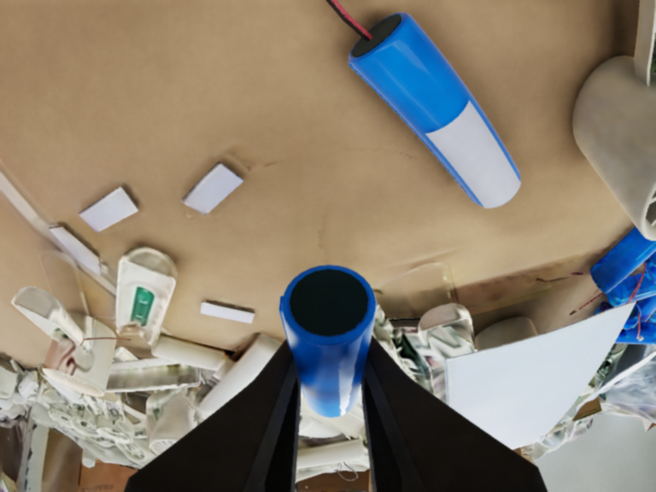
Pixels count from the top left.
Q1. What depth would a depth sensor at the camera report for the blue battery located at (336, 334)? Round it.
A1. 0.07 m

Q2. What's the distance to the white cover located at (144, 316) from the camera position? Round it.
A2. 0.21 m

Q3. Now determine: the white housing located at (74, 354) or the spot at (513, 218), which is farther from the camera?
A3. the white housing located at (74, 354)

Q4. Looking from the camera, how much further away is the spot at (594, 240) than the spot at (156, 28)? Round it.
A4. 0.08 m

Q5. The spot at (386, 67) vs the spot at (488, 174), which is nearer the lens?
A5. the spot at (386, 67)

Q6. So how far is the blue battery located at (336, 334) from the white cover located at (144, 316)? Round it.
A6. 0.19 m

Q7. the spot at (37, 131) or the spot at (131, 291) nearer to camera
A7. the spot at (37, 131)

